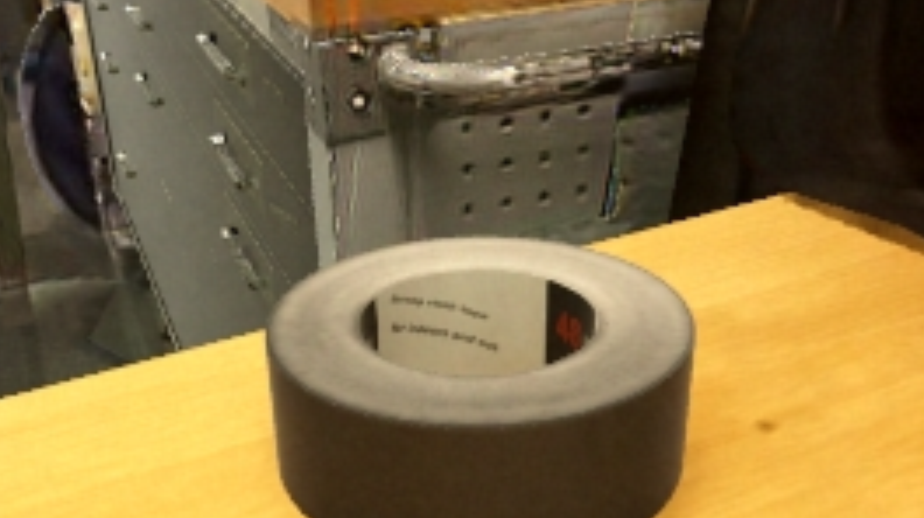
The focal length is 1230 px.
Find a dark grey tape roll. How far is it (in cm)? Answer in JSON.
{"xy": [568, 393], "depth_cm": 32.4}
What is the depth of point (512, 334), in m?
0.404
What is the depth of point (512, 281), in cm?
39.4
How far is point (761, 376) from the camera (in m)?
0.420
